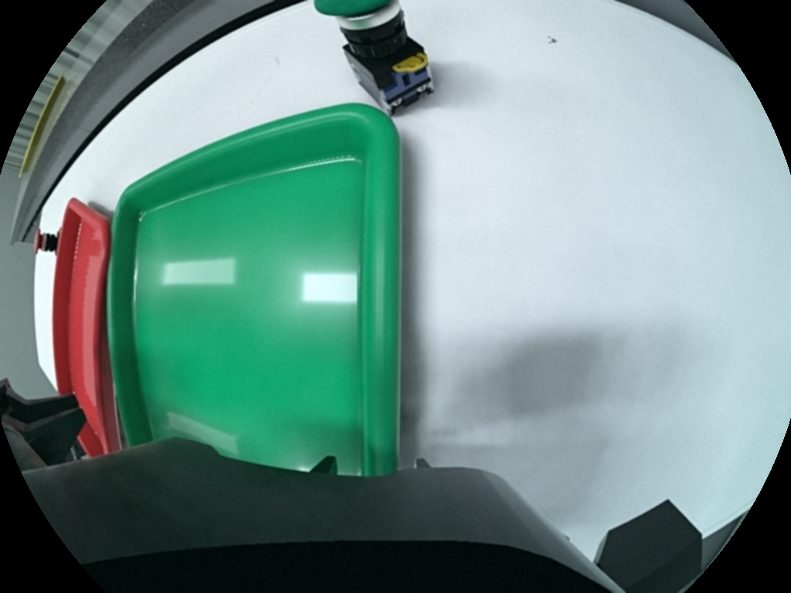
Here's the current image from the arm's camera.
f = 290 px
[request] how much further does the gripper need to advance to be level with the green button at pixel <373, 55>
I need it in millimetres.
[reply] 5
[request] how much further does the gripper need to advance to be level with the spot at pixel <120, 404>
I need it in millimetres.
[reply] 34
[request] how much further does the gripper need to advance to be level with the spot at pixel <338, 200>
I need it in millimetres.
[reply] 37
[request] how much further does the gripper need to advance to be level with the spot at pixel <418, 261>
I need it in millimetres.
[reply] 29
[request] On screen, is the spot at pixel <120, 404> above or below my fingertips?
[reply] above
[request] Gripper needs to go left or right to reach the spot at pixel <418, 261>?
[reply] right
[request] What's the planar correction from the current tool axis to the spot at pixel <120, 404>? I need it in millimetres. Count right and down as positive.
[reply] -232, 21
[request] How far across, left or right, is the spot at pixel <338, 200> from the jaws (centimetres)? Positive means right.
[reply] -1.9
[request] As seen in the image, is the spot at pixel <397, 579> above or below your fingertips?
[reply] below
